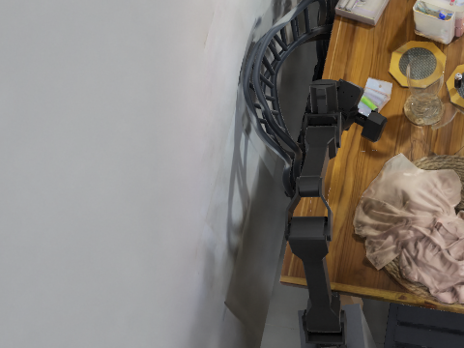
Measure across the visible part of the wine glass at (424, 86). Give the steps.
Real span ≈ 7.5 cm
Edge pixels: (407, 86), (441, 86)
Span in pixels = 441 - 407 = 34 px
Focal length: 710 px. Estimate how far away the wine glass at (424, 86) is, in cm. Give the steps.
Depth = focal length · real span / span in pixels = 710 · 7.5 / 34 = 156.6 cm
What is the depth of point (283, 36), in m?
1.932
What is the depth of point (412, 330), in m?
1.817
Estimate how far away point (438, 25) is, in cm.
174.8
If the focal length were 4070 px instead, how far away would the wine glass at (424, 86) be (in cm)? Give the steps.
Depth = focal length · real span / span in pixels = 4070 · 7.5 / 34 = 897.8 cm
